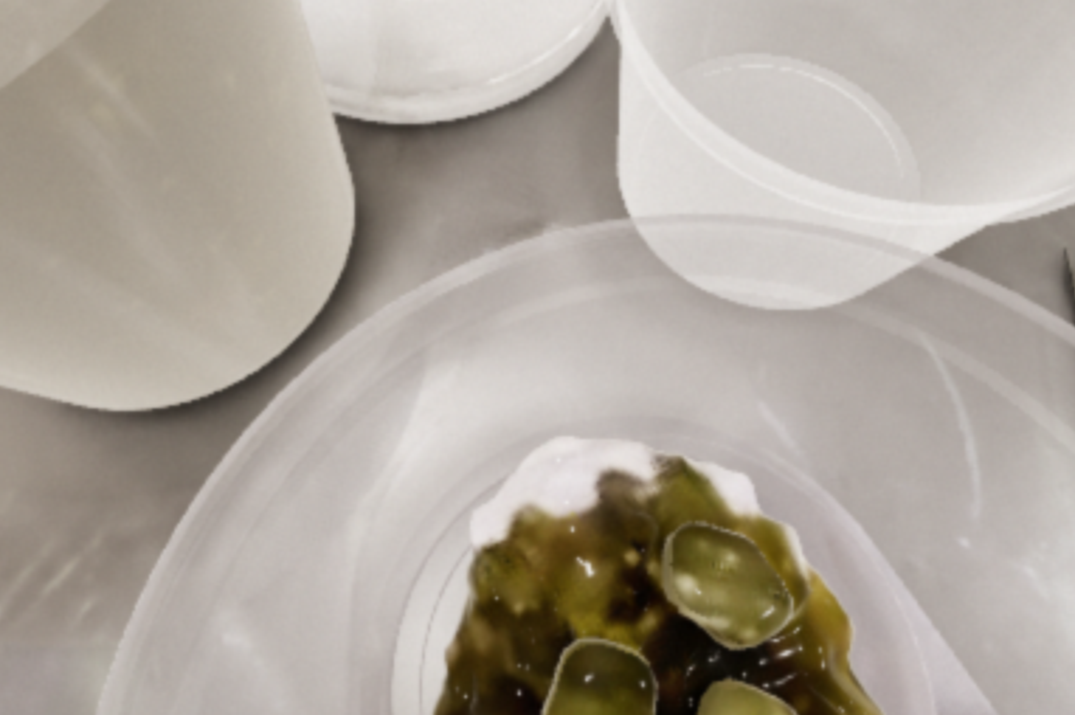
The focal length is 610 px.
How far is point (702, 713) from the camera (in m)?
0.126
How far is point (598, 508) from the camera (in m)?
0.148
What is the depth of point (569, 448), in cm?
15.4
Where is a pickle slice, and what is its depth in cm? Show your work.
Position in the image: (710, 567)
Endpoints: (684, 615), (762, 553)
Span in pixels = sqrt((762 - 684)^2 + (615 - 553)^2) = 100 px
Actual span ≈ 2.3 cm
Depth = focal length * actual span / span in pixels = 610 * 2.3 / 100 = 14.0 cm
